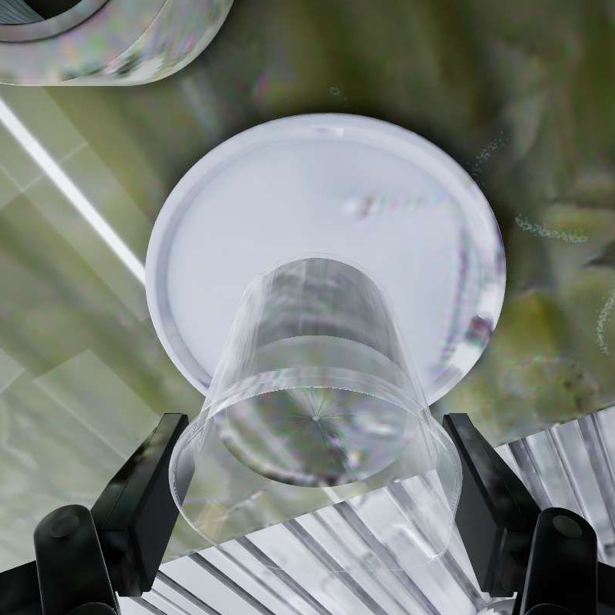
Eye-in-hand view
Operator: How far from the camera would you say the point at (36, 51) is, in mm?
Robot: 96 mm
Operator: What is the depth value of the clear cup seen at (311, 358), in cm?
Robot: 8.8 cm
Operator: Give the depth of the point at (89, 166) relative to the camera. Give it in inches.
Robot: 6.4 in
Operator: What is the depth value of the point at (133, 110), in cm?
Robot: 15.3 cm
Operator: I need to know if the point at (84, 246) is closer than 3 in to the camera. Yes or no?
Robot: No
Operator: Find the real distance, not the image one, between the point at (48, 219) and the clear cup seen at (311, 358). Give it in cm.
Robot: 15.0 cm
